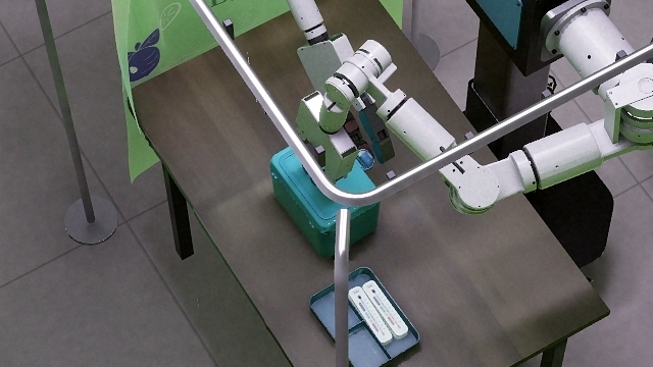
Find the depth of the white thermometer at pixel (373, 323).
A. 265 centimetres
B. 161 centimetres
C. 436 centimetres
C.
Tell me whether the spot at pixel (559, 33) is closer to the camera than the spot at pixel (155, 239).
A. No
B. Yes
B.
how far away is the spot at pixel (596, 145) from the camera in this shot
A. 750 centimetres
B. 401 centimetres
C. 214 centimetres
D. 114 centimetres
B.
camera to the spot at pixel (605, 327) distance pls
A. 1057 centimetres
B. 2153 centimetres
C. 254 centimetres
D. 519 centimetres
D.
